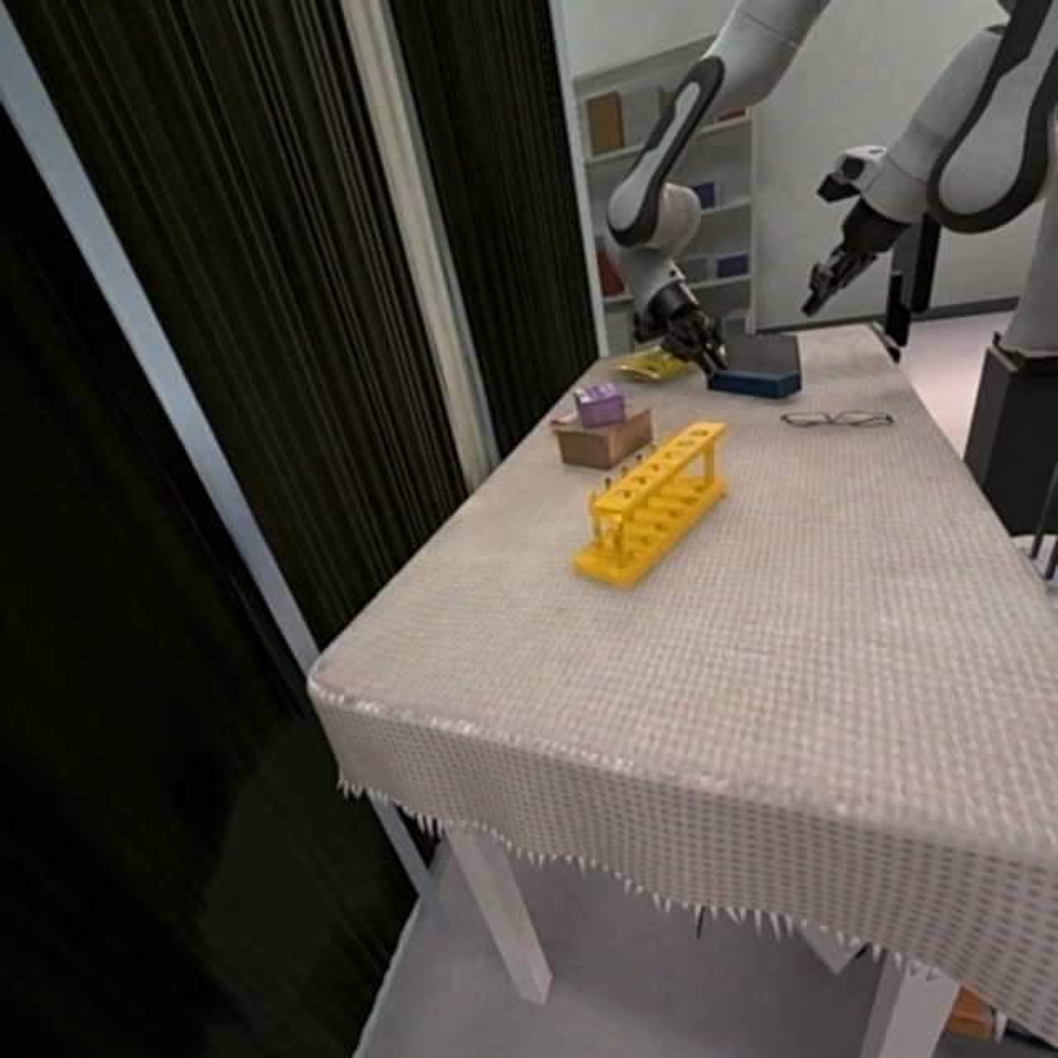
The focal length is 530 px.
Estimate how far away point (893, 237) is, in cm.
69.0
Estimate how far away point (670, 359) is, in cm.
107.7
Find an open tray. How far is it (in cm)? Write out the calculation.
Pixel: (777, 372)
Endpoints: (753, 396), (754, 333)
Size in pixels = √((754 - 753)² + (396 - 333)²) = 63 px
Real size ≈ 10.4 cm
Depth = focal length · real size / size in pixels = 530 · 10.4 / 63 = 87.5 cm
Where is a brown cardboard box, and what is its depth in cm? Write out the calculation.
Pixel: (637, 433)
Endpoints: (560, 451), (651, 429)
Size in pixels = √((651 - 560)² + (451 - 429)²) = 94 px
Real size ≈ 13.8 cm
Depth = focal length · real size / size in pixels = 530 · 13.8 / 94 = 77.8 cm
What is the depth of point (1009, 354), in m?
0.811
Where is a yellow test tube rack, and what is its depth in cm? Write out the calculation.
Pixel: (670, 505)
Endpoints: (621, 469), (684, 532)
Size in pixels = √((684 - 621)² + (532 - 469)²) = 89 px
Real size ≈ 9.4 cm
Depth = focal length · real size / size in pixels = 530 · 9.4 / 89 = 56.0 cm
